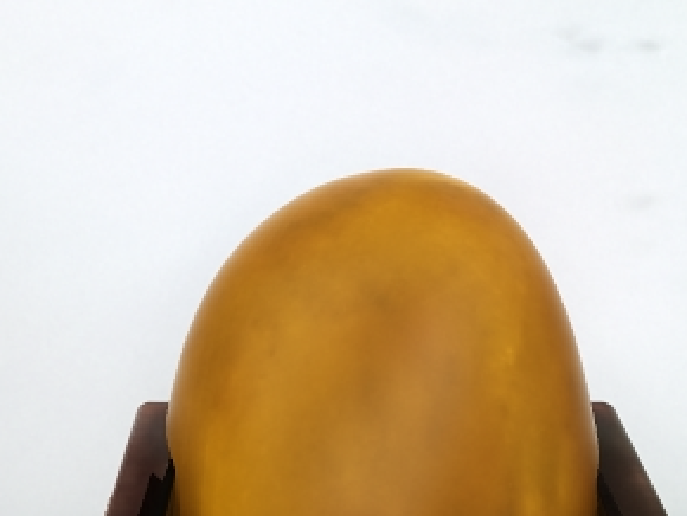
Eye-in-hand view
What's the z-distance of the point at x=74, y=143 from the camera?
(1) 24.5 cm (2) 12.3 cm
1
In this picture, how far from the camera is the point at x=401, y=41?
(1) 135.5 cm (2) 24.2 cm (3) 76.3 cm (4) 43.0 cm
2
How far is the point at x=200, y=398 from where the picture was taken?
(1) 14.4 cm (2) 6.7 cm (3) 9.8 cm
1
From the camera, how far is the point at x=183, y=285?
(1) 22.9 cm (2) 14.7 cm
1
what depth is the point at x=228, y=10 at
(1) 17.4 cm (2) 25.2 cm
2
